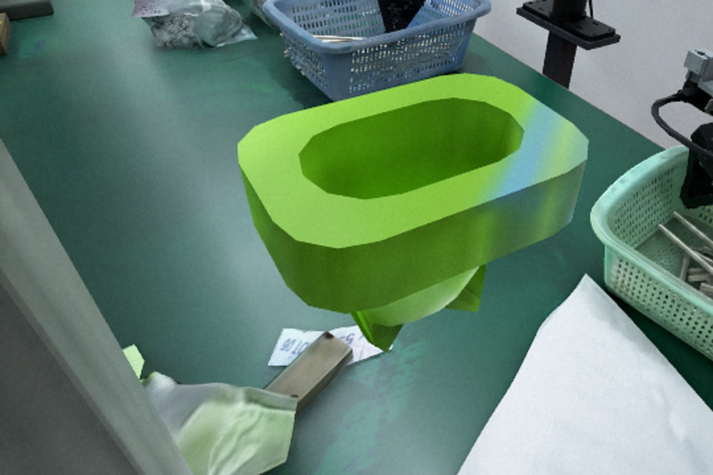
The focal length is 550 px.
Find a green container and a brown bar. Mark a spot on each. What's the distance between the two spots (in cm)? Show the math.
Green container: pixel (415, 184), depth ≈ 20.2 cm
Brown bar: pixel (306, 385), depth ≈ 44.2 cm
Offset across the image ≈ 16.5 cm
Depth offset = 44.2 − 20.2 = 24.0 cm
Total distance = √(offset across the image² + depth offset²) = √(16.5² + 24.0²) = 29.1 cm
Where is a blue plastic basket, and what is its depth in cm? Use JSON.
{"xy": [339, 65], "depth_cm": 77.0}
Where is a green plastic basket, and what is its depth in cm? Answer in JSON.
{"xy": [642, 264], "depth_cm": 45.5}
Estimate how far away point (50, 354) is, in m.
0.10
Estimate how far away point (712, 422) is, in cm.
43.6
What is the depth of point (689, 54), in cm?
50.0
